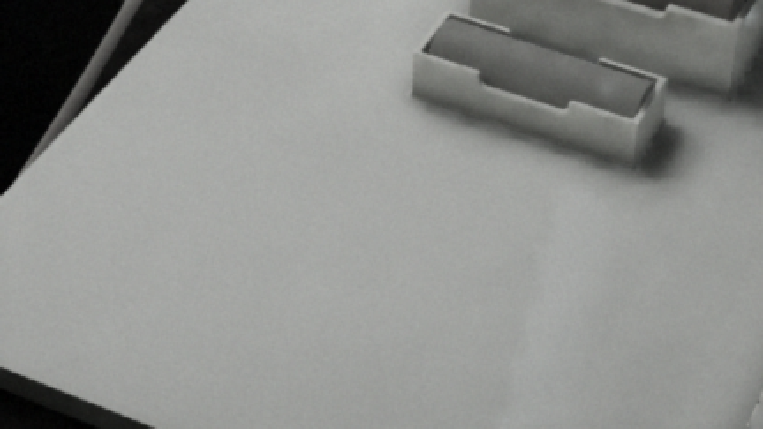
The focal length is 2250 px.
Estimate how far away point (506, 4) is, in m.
0.52
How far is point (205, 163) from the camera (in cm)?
48.8
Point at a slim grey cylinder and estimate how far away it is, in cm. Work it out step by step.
Position in the image: (528, 66)
Edges: (433, 40), (642, 106)
Span in pixels = √((642 - 433)² + (106 - 40)²) = 219 px
Real span ≈ 5.0 cm
Depth = focal length · real span / span in pixels = 2250 · 5.0 / 219 = 51.4 cm
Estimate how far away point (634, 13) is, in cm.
50.8
